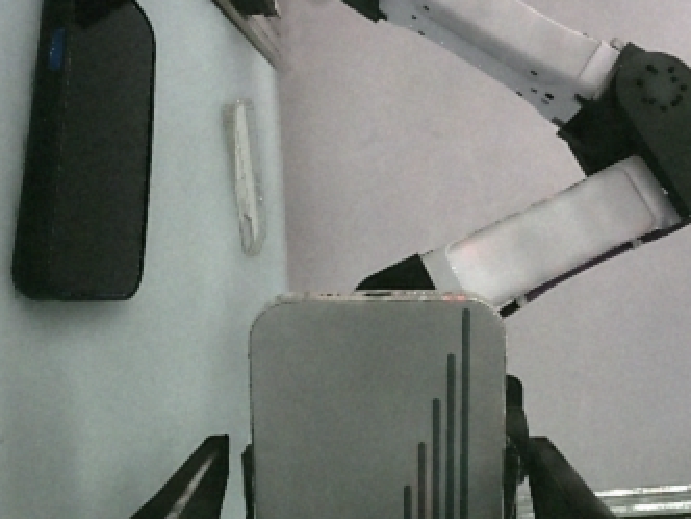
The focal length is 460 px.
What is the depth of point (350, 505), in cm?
13.1
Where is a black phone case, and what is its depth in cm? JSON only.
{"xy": [48, 134], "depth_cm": 17.2}
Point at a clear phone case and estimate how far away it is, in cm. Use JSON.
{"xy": [248, 136], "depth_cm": 48.8}
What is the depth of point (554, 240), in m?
0.328
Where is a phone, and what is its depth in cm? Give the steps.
Location: (386, 467)
Endpoints: (252, 452), (503, 452)
Apparent span = 503 - 252 = 251 px
True span ≈ 7.0 cm
Depth = focal length · true span / apparent span = 460 · 7.0 / 251 = 12.8 cm
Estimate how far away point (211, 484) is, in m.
0.123
